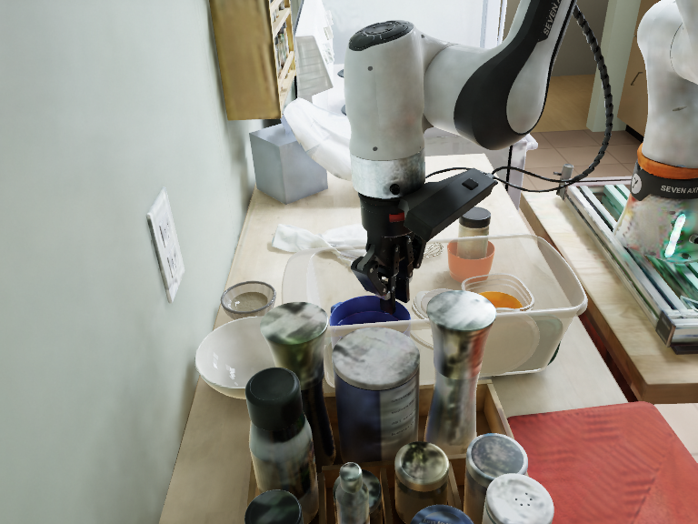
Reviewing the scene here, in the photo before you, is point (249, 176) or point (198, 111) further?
point (249, 176)

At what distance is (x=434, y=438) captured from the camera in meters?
0.609

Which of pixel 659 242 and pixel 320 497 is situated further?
pixel 659 242

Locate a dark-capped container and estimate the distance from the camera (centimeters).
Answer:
(274,389), 47.5 centimeters

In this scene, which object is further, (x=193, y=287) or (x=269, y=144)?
(x=269, y=144)

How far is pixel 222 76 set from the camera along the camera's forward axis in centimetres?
100.5

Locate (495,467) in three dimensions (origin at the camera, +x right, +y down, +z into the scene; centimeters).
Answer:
(13.0, 18.2, 50.9)

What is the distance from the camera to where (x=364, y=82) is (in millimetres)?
594

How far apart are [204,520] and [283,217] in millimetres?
658

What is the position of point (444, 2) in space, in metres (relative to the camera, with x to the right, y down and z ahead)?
(0.381, -1.032, 2.287)

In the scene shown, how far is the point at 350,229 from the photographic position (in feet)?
3.515

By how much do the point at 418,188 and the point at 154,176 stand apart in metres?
0.295

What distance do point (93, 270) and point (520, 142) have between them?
1.350 metres

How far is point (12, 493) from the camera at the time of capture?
1.112 ft

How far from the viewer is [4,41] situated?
35.6 centimetres

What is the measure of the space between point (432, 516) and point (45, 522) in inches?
10.87

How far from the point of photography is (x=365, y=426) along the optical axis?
0.559m

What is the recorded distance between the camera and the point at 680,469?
605mm
